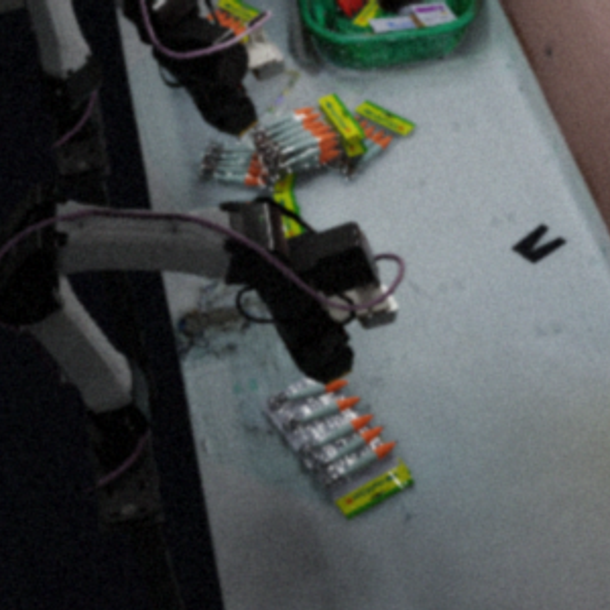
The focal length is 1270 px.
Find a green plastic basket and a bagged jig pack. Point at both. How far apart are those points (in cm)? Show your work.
Green plastic basket: pixel (316, 17), depth ≈ 211.2 cm
Bagged jig pack: pixel (381, 125), depth ≈ 193.4 cm
Difference in the image plane ≈ 22.5 cm
Depth difference = 211.2 - 193.4 = 17.8 cm
Straight-line distance = √(difference in the image plane² + depth difference²) = √(22.5² + 17.8²) = 28.7 cm
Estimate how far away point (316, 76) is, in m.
2.04
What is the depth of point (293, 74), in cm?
204.7
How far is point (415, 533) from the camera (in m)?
1.52
